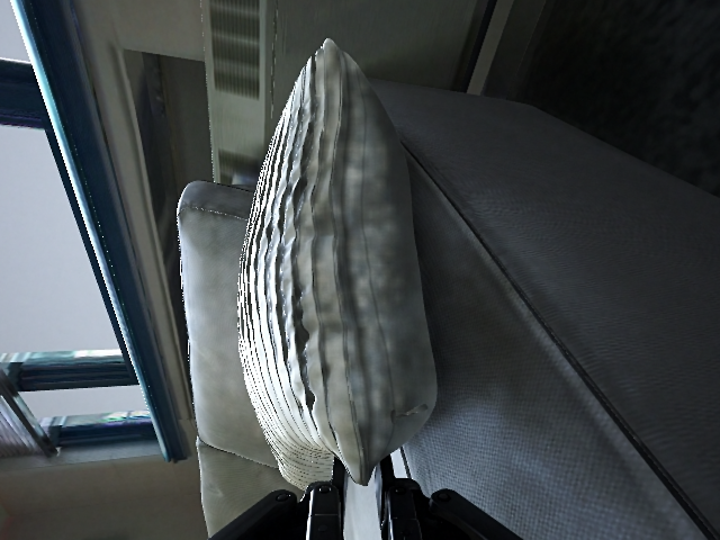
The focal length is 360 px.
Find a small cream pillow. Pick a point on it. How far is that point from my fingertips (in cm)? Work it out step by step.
Where the fingertips would meet: at (360, 466), depth ~ 19.8 cm
Small cream pillow: at (306, 330), depth ~ 20.2 cm
Forward = object depth - fingertip depth = 20.2 - 19.8 = 0.4 cm
Right of the fingertips ~ -3.1 cm
Down from the fingertips ~ -7.5 cm
Total distance = sqrt(forward**2 + right**2 + down**2) = sqrt(0.4**2 + (-3.1)**2 + (-7.5)**2) = 8.1 cm
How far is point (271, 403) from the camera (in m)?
0.226
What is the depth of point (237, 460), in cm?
121.2
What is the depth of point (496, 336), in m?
0.219
